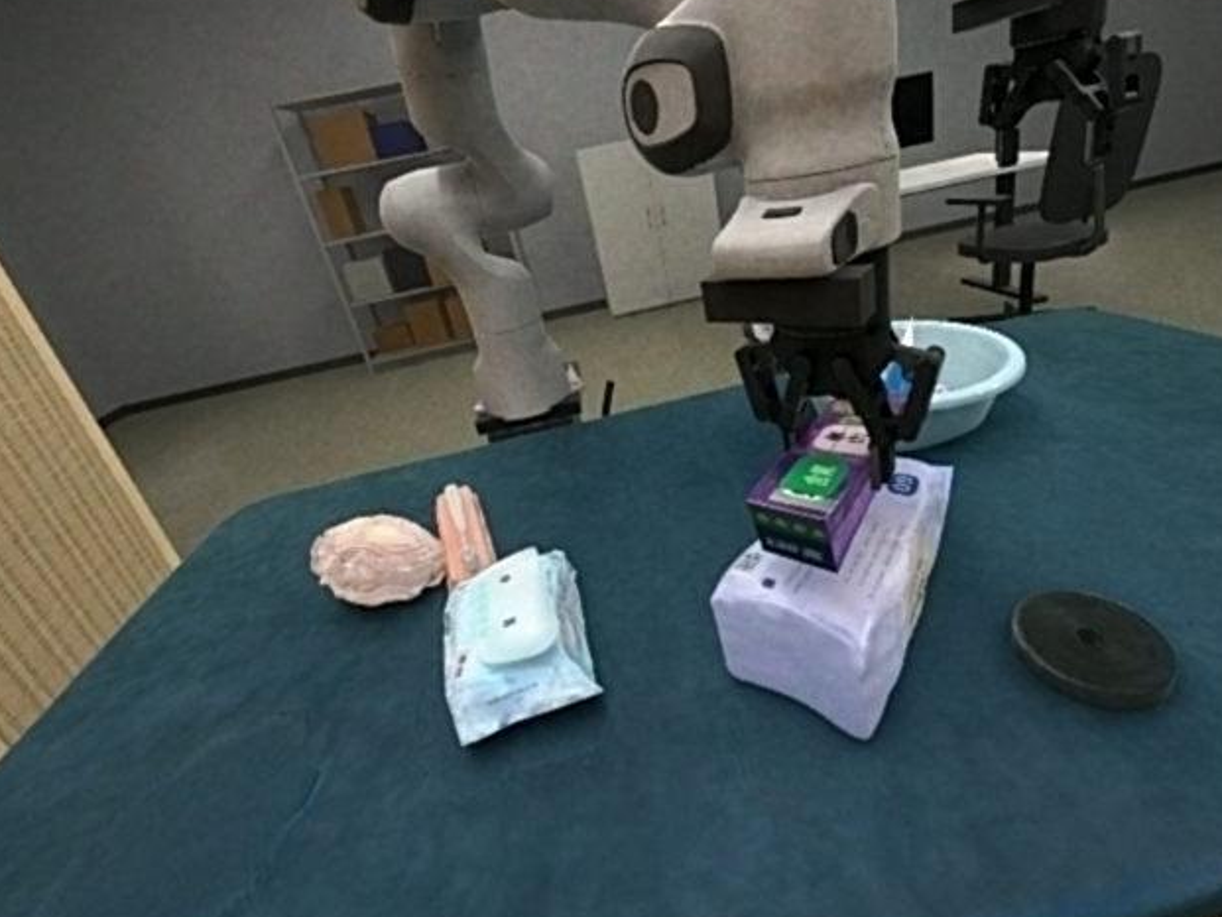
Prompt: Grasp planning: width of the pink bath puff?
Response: 85 millimeters

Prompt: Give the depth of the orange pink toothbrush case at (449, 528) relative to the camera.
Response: 646 millimeters

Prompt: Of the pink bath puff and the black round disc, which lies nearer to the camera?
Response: the black round disc

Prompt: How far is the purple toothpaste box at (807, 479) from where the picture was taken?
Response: 370 millimeters

